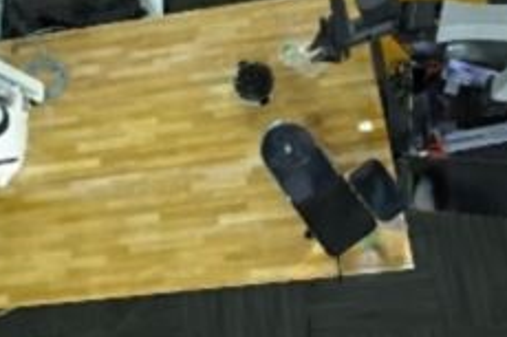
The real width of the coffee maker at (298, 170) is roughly 11.6 cm.
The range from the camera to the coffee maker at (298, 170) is 69.8 cm.
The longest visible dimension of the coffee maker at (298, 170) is 30.2 cm.
